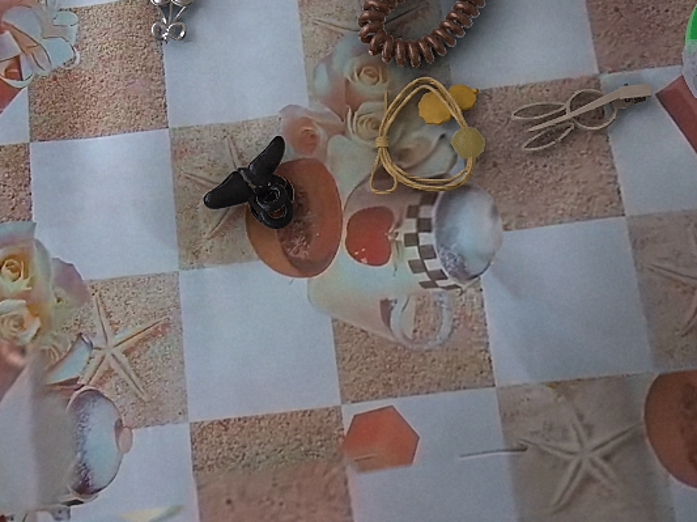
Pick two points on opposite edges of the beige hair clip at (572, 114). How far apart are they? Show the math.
True size ≈ 5.7 cm
Edges: (525, 130), (651, 88)
Apparent size = √((651 - 525)² + (130 - 88)²) = 133 px
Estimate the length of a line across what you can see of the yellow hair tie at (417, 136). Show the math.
True size ≈ 4.8 cm
Edges: (379, 131), (483, 147)
Apparent size = √((483 - 379)² + (147 - 131)²) = 105 px
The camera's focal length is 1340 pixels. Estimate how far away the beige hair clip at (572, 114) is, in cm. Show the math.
Distance = focal length · true size / apparent size = 1340 · 5.7 / 133 = 57.4 cm
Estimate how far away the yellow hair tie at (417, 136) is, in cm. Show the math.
Distance = focal length · true size / apparent size = 1340 · 4.8 / 105 = 61.3 cm
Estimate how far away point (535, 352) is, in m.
0.564
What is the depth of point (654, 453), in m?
0.548
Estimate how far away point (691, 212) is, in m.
0.576
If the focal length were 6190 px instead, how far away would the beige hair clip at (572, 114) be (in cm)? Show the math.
Distance = focal length · true size / apparent size = 6190 · 5.7 / 133 = 265.3 cm
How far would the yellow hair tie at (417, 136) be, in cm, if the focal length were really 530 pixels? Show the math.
Distance = focal length · true size / apparent size = 530 · 4.8 / 105 = 24.2 cm
